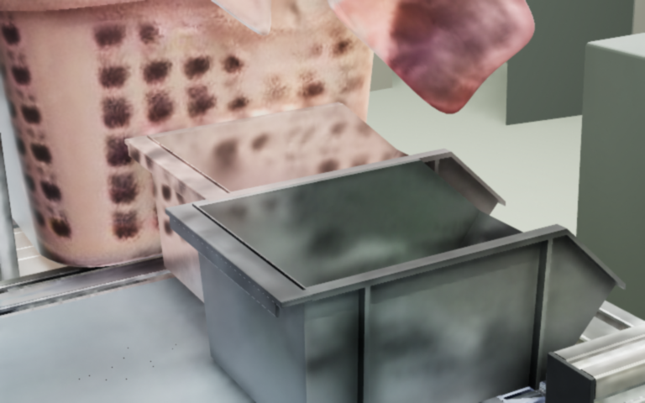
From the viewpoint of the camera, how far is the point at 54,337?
1.967ft

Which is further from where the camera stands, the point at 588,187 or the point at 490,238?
the point at 588,187

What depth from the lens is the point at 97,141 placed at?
65.3 centimetres

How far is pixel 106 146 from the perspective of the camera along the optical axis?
2.154 feet

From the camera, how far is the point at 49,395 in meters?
0.54

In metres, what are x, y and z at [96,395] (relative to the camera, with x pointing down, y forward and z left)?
(0.094, 0.540, 0.109)

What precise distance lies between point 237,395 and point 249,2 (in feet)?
0.74

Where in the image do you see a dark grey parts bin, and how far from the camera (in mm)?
(287, 301), 441 mm

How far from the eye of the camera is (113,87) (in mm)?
645

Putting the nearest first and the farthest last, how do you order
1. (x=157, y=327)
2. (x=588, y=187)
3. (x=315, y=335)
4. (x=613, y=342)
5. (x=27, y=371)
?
(x=315, y=335) → (x=613, y=342) → (x=27, y=371) → (x=157, y=327) → (x=588, y=187)

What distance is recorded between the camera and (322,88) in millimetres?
710

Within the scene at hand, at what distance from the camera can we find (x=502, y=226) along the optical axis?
0.61m

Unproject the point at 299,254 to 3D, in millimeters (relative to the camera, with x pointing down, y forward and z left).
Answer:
(28, 579, 12)

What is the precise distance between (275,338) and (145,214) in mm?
223

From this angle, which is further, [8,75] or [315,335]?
[8,75]

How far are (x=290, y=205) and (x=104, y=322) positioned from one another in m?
0.13

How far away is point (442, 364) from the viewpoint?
502mm

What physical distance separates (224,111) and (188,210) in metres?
0.16
